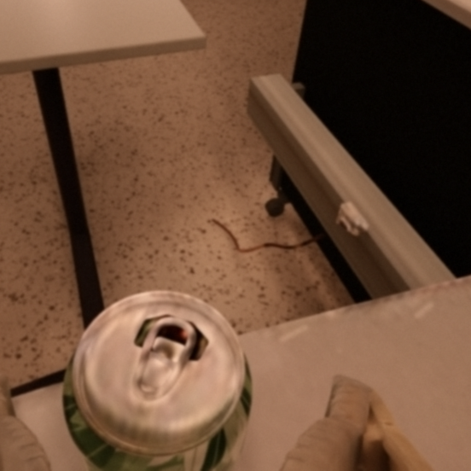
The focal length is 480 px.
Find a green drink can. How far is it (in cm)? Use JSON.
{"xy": [165, 410], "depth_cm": 14.0}
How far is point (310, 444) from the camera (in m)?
0.107
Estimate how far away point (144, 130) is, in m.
1.912
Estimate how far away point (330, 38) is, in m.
1.093
